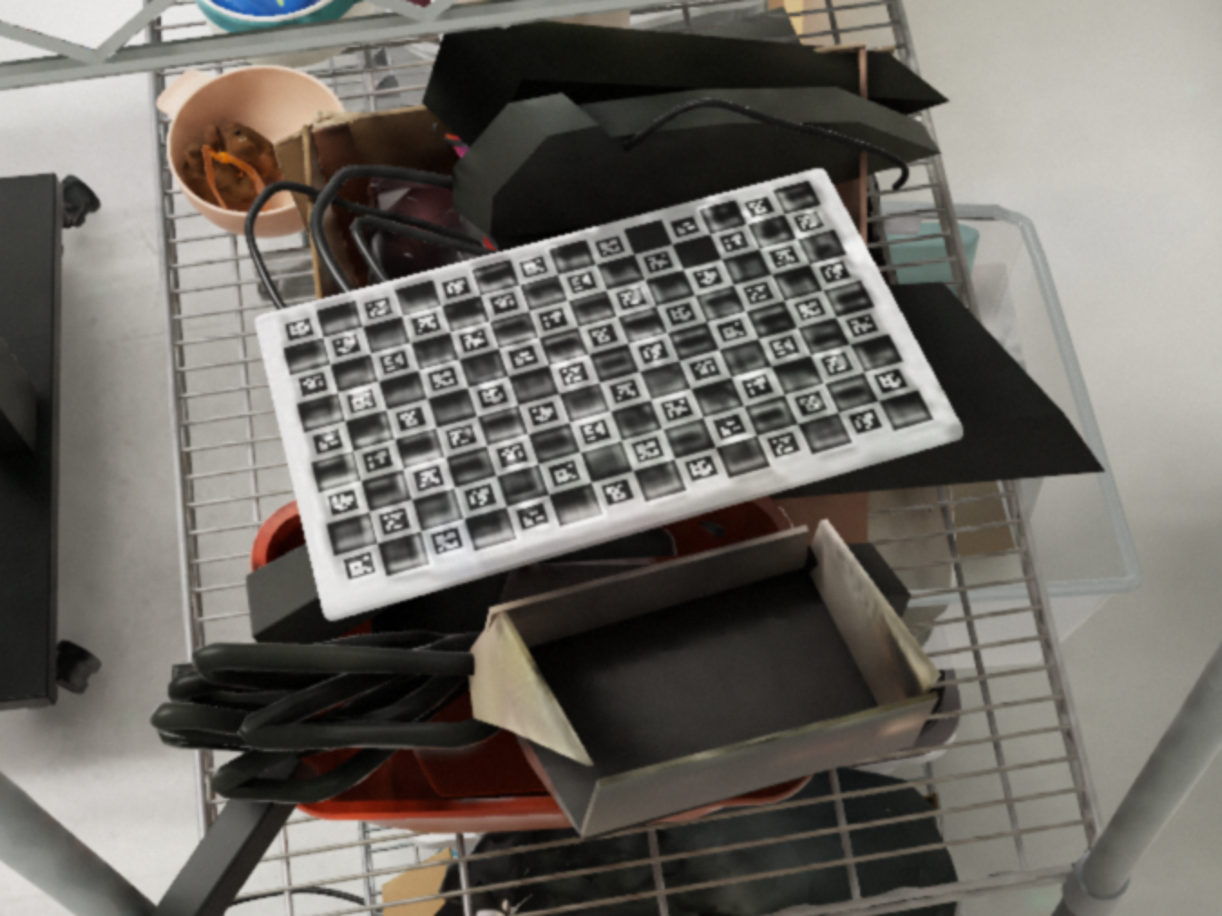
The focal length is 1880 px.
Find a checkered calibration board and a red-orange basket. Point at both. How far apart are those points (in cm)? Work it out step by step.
Checkered calibration board: at (435, 428), depth ≈ 87.3 cm
Red-orange basket: at (464, 743), depth ≈ 83.8 cm
Gap across the image ≈ 14.6 cm
Depth gap = 87.3 - 83.8 = 3.5 cm
Straight-line distance = √(gap across the image² + depth gap²) = √(14.6² + 3.5²) = 15.0 cm
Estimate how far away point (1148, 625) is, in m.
1.978
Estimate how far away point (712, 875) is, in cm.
145.0
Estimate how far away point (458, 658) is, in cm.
84.0
